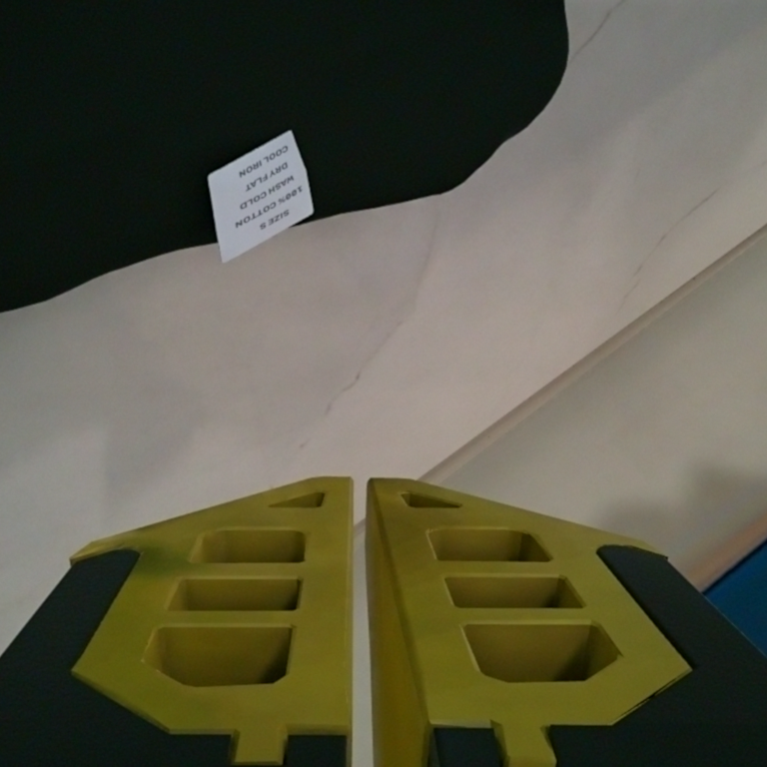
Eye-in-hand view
the spot at pixel (x=278, y=121) depth (from camera): 26.1 centimeters
the spot at pixel (x=737, y=613) horizontal offset from tool tip: right: 19.2 centimeters
fingertip approach distance the spot at pixel (x=384, y=220): 24.0 centimeters
gripper advance to level with the spot at pixel (x=737, y=613): 26.0 centimeters
